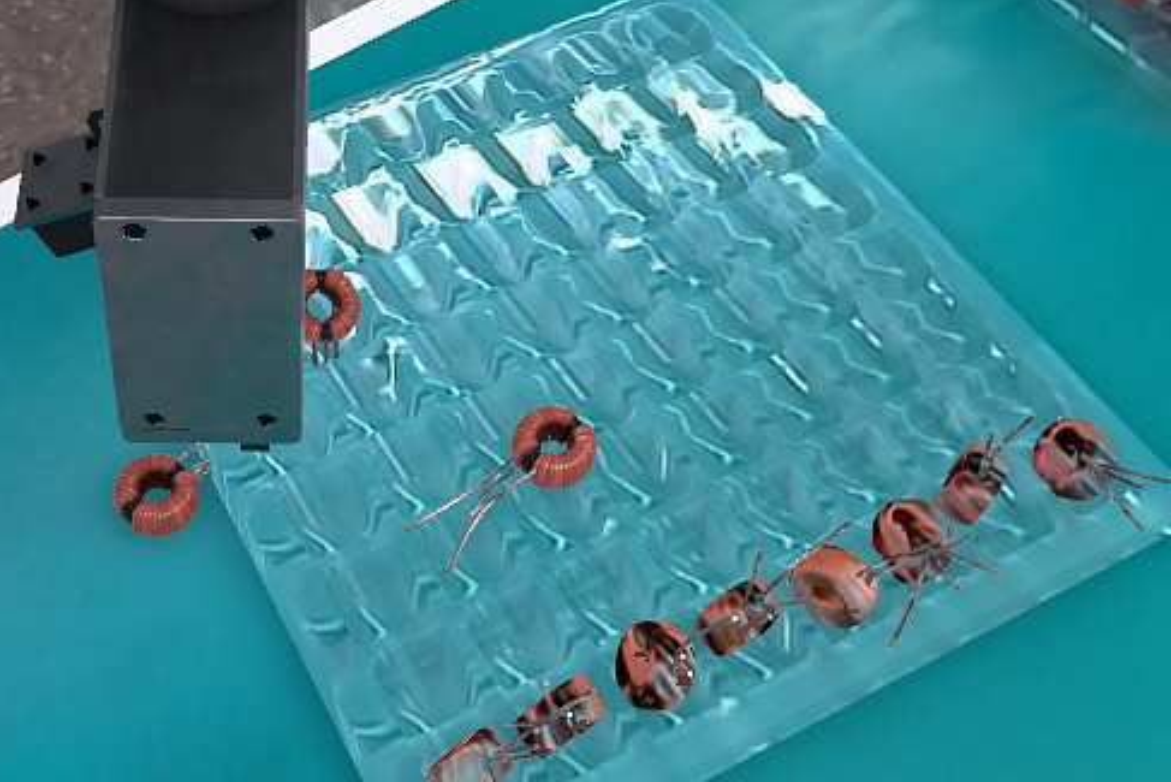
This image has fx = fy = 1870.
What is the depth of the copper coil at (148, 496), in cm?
59.4
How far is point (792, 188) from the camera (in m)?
0.696
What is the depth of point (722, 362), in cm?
64.3
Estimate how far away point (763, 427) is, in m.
0.627
